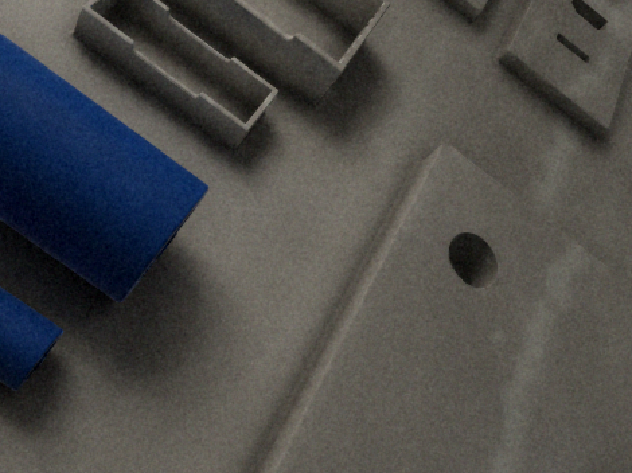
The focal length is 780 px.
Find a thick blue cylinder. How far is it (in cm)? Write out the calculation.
Location: (80, 153)
Edges: (4, 223), (92, 100)
Apparent span = √((92 - 4)² + (223 - 100)²) = 151 px
Actual span ≈ 3.2 cm
Distance from the camera = focal length · actual span / apparent span = 780 · 3.2 / 151 = 16.5 cm
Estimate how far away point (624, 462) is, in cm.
21.6
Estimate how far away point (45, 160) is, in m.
0.160
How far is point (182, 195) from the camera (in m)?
0.169
